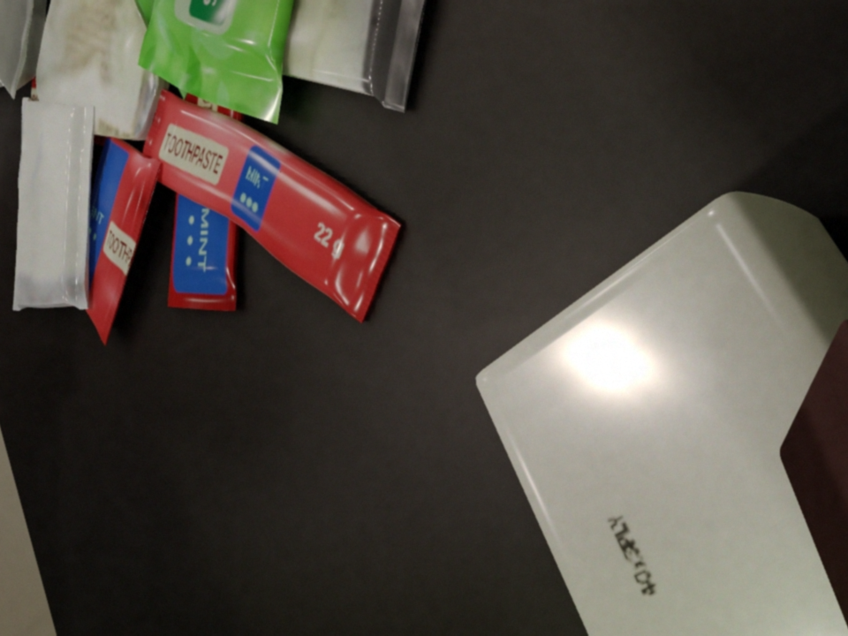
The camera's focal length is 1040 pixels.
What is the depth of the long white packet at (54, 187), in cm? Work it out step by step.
True span ~ 10.0 cm
Edge pixels: (50, 307), (58, 103)
Span in pixels = sqrt((58 - 50)**2 + (307 - 103)**2) = 204 px
Depth = focal length * true span / span in pixels = 1040 * 10.0 / 204 = 51.0 cm
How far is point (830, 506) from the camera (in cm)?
9.4
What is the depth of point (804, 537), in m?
0.207
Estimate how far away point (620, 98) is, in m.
0.299
